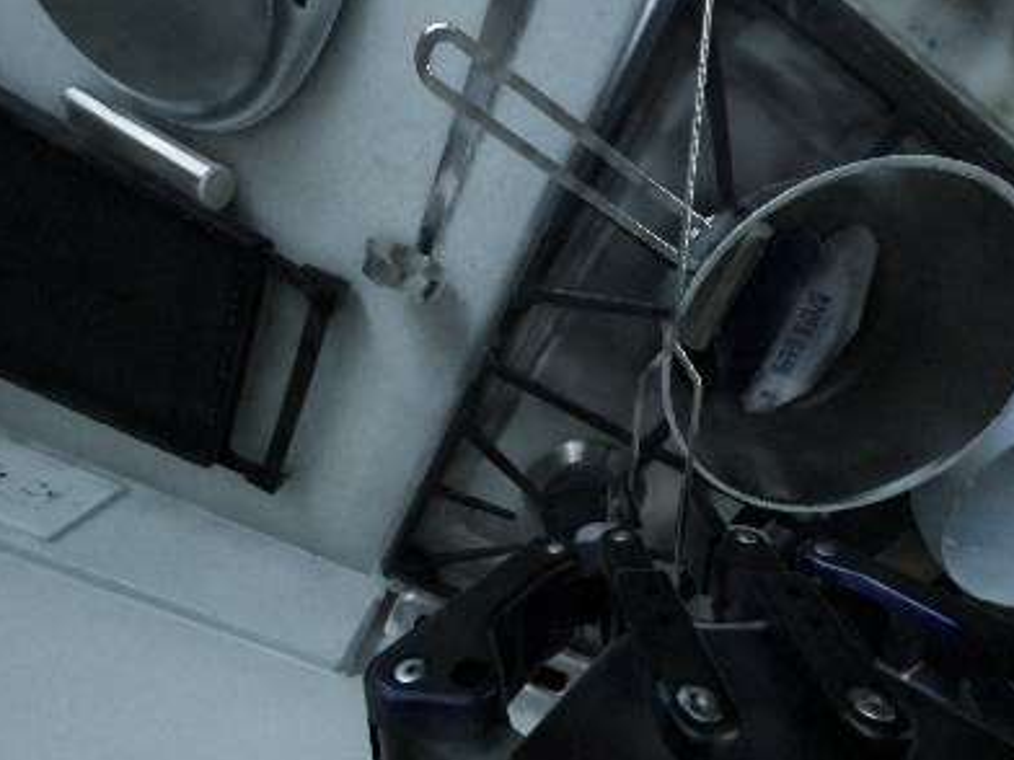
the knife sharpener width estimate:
3 inches
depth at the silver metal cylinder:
12 inches
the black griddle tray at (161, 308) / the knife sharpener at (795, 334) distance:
18 inches
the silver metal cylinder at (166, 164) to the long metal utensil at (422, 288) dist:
7 inches
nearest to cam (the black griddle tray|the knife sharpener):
The knife sharpener
